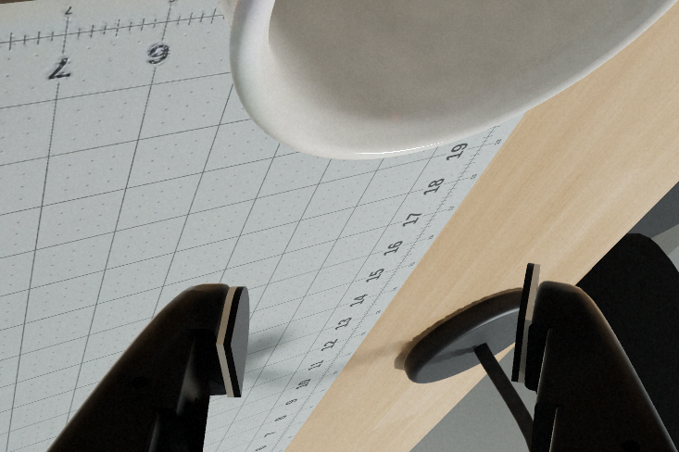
Q1. how far do I still have to push forward to be even with pixel 505,86
A1. 5.4 centimetres

Q2. How far ahead of the fingertips, along the approach axis, is pixel 236,44?
A2. 2.0 centimetres

Q3. Looking at the image, is pixel 505,86 situated on the gripper's left or right?
A3. right

